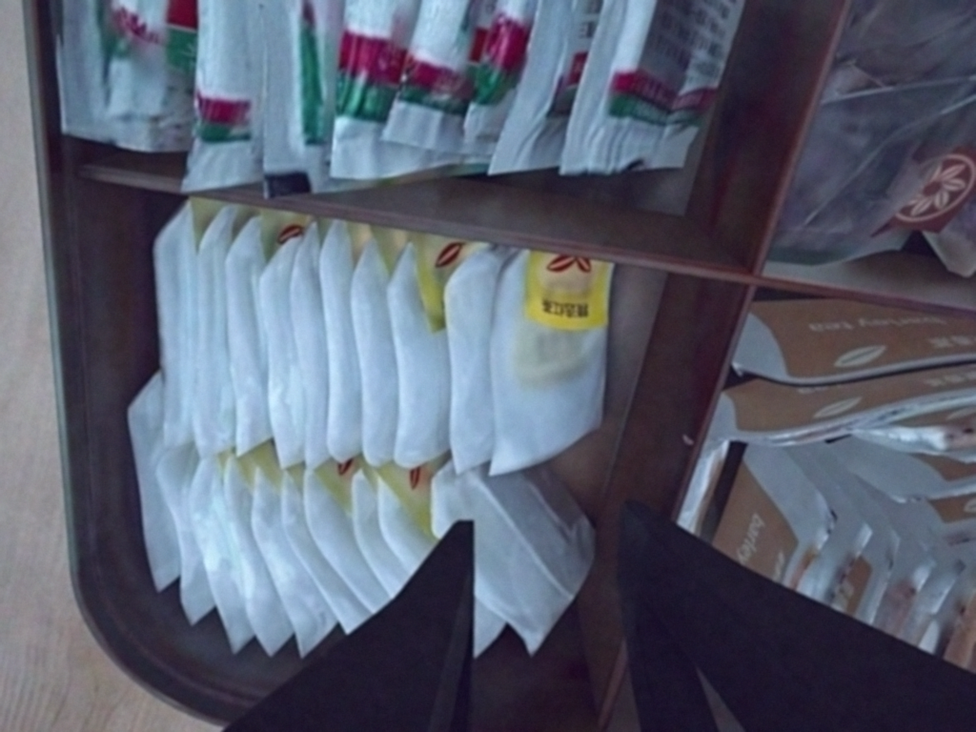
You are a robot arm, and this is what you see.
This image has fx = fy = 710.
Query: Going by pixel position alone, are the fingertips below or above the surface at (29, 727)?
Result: Above.
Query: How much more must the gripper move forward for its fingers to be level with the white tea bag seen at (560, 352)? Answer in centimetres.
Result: 6.8 centimetres.
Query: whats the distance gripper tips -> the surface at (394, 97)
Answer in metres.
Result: 0.080 metres.
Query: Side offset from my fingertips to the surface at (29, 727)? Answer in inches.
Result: 7.0 inches to the left.
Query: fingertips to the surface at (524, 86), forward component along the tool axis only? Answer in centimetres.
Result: 2.9 centimetres.
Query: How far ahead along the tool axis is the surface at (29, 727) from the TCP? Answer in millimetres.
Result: 92 millimetres.
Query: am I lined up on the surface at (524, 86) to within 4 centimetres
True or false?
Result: False.
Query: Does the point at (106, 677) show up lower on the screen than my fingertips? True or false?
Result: True.
